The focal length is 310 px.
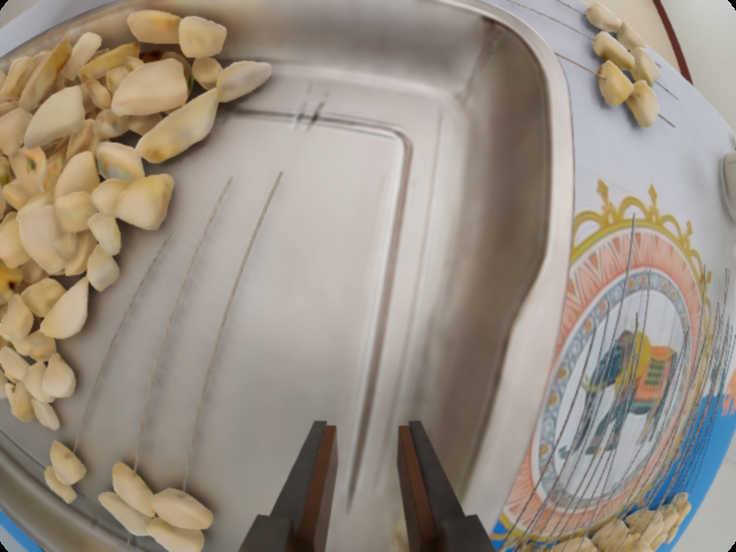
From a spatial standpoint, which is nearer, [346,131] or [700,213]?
[346,131]

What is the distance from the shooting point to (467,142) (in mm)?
139

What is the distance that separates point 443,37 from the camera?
111 mm

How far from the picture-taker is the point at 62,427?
127 millimetres

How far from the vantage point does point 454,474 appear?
0.103 metres

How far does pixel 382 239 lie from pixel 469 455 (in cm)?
9.6

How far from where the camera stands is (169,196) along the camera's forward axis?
0.128 meters

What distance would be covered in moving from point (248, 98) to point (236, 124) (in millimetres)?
17

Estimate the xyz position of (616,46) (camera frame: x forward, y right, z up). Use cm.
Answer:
(13.3, 18.4, 16.9)

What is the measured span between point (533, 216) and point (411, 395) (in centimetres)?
9.6

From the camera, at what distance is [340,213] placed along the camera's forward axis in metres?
0.136

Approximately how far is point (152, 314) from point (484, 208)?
168mm

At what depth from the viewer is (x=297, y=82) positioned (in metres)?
0.136

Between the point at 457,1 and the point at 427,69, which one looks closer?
the point at 457,1

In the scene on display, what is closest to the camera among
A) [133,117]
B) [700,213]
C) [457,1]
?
[457,1]

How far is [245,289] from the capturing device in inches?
5.27

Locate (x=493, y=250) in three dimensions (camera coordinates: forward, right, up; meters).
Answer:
(0.121, 0.051, 0.011)
